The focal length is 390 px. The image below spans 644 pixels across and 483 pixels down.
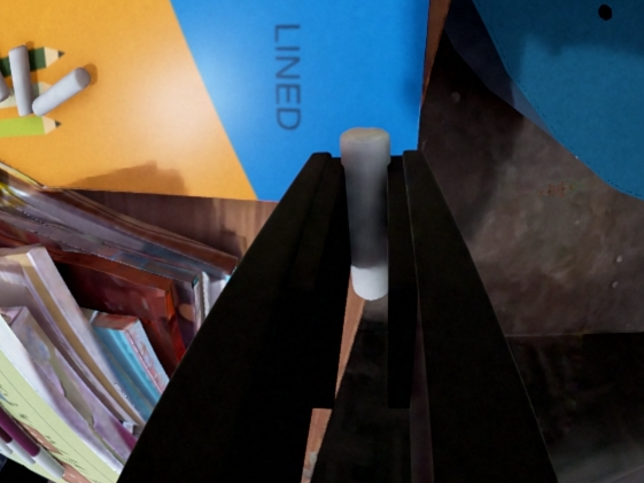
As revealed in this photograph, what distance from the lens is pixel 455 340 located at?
3.1 centimetres

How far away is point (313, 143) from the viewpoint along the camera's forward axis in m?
0.13

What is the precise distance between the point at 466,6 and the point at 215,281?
26.2 cm

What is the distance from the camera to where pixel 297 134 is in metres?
0.13

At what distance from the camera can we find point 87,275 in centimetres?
14.6

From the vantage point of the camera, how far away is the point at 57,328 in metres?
0.13

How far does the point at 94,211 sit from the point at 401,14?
154mm

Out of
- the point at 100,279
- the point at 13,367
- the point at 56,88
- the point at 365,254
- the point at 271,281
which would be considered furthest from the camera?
the point at 100,279

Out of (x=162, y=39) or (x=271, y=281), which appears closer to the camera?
(x=271, y=281)

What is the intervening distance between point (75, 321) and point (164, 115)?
8.5 cm

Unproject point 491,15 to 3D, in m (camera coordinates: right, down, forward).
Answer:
(0.117, -0.160, 0.220)

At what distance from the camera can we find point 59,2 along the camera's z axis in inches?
4.33

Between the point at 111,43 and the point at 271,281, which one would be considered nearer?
the point at 271,281

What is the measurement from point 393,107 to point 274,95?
0.04m

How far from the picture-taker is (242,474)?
2.5cm

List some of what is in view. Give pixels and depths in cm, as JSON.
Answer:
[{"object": "purple felt pen", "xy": [22, 438], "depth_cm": 13.8}]

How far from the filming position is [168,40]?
116 millimetres

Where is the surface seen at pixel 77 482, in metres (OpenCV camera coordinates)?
(-0.158, 0.152, 0.178)
